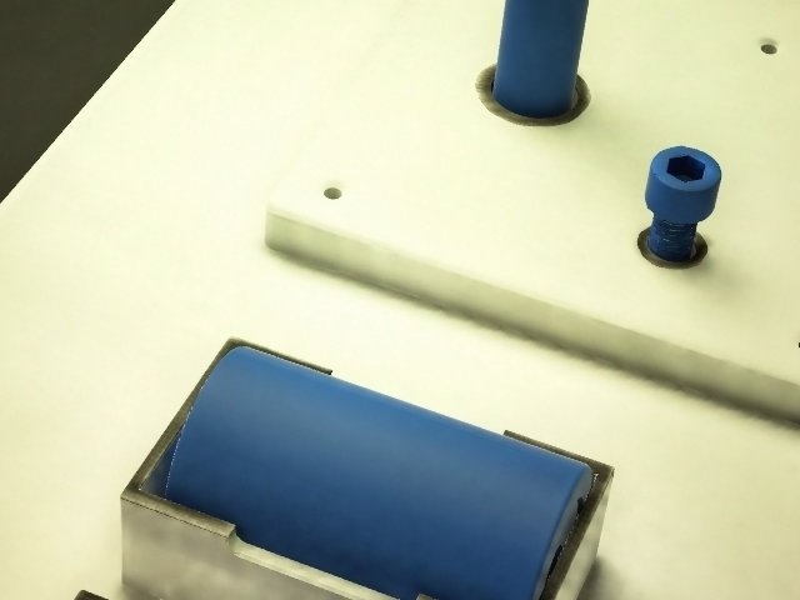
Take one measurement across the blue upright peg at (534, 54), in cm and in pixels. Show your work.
Actual size ≈ 1.5 cm
Endpoints: (498, 50), (578, 61)
Apparent size = √((578 − 498)² + (61 − 50)²) = 81 px
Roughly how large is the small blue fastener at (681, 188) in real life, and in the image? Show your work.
Actual size ≈ 2.1 cm
Endpoints: (665, 259), (691, 147)
Apparent size = √((691 − 665)² + (259 − 147)²) = 115 px
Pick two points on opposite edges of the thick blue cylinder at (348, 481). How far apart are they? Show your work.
Actual size ≈ 5.9 cm
Endpoints: (183, 425), (559, 554)
Apparent size = √((559 − 183)² + (554 − 425)²) = 398 px
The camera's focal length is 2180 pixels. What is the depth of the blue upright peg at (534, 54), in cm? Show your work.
Distance from the camera = focal length × actual size / apparent size = 2180 × 1.5 / 81 = 40.4 cm
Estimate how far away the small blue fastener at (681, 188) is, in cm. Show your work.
Distance from the camera = focal length × actual size / apparent size = 2180 × 2.1 / 115 = 39.8 cm
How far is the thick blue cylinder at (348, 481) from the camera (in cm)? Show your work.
Distance from the camera = focal length × actual size / apparent size = 2180 × 5.9 / 398 = 32.3 cm
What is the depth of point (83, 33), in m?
0.460
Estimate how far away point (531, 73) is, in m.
0.415
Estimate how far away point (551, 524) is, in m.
0.314
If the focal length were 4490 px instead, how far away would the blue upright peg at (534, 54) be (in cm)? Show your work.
Distance from the camera = focal length × actual size / apparent size = 4490 × 1.5 / 81 = 83.1 cm
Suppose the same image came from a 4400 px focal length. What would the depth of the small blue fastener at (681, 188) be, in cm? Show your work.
Distance from the camera = focal length × actual size / apparent size = 4400 × 2.1 / 115 = 80.3 cm
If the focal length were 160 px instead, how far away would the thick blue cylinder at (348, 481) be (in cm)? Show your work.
Distance from the camera = focal length × actual size / apparent size = 160 × 5.9 / 398 = 2.4 cm
